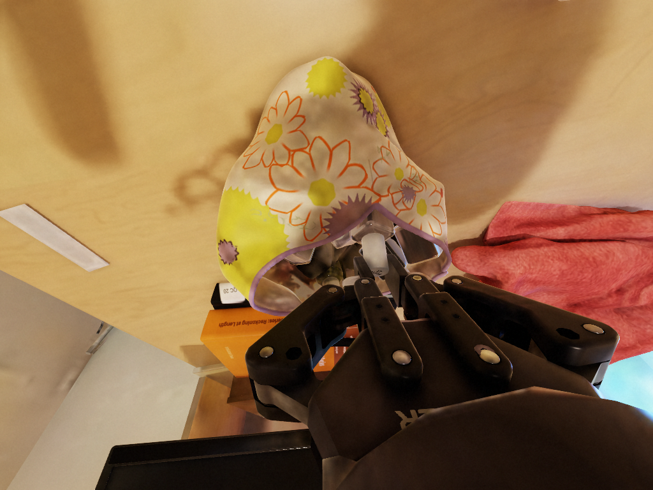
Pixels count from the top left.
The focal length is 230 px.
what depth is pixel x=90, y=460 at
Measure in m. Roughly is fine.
0.78 m.
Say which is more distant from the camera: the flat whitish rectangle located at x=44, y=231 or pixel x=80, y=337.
Pixel x=80, y=337.
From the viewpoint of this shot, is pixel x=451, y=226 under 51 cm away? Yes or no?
Yes.
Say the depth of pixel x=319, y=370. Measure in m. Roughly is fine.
0.39 m.
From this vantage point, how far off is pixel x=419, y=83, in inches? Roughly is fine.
7 in.
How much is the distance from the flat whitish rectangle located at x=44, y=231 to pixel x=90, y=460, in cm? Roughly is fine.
105 cm.
